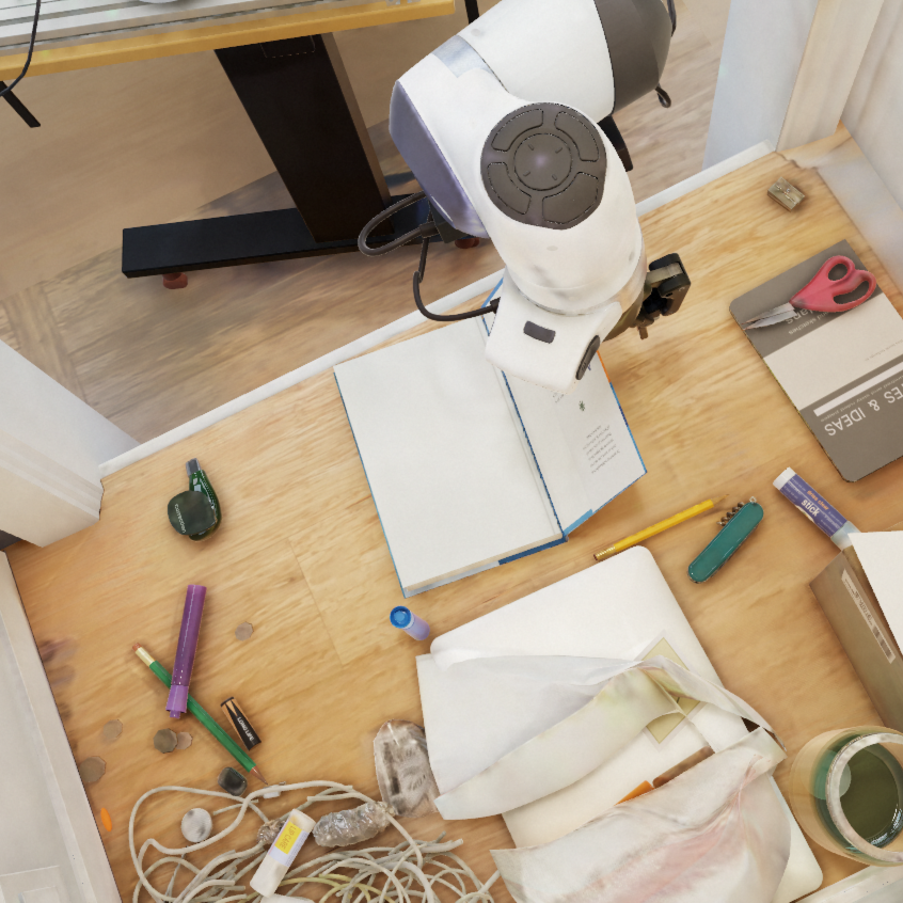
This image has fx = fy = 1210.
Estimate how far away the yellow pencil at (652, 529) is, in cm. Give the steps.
Actual size: about 13.6 cm
Endpoints: (594, 557), (728, 494)
Size in the image = sqrt((728 - 594)^2 + (557 - 494)^2) = 148 px
Distance from the camera = focal length * actual size / size in the image = 1210 * 13.6 / 148 = 111.2 cm
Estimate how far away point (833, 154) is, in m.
1.209
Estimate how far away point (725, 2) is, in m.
2.117
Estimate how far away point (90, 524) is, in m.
1.183
